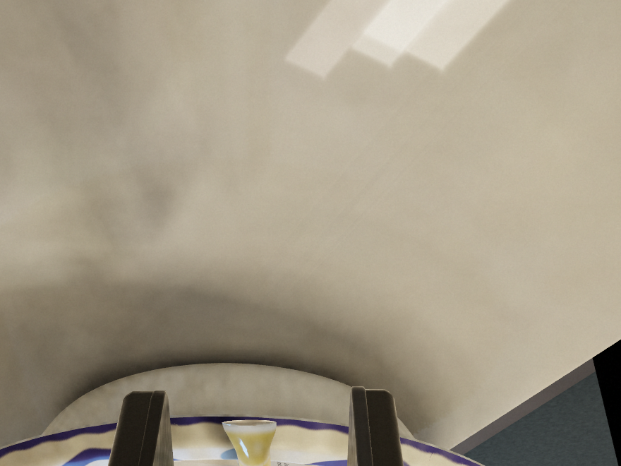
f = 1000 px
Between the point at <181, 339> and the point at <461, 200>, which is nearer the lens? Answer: point at <461, 200>
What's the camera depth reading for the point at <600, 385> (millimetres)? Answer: 753
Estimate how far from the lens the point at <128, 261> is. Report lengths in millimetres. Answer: 197
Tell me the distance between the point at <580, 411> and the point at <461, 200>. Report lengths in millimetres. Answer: 1935
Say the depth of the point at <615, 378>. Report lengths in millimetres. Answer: 742
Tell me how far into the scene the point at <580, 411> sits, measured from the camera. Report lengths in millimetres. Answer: 2016
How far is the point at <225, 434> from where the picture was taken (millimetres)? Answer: 181
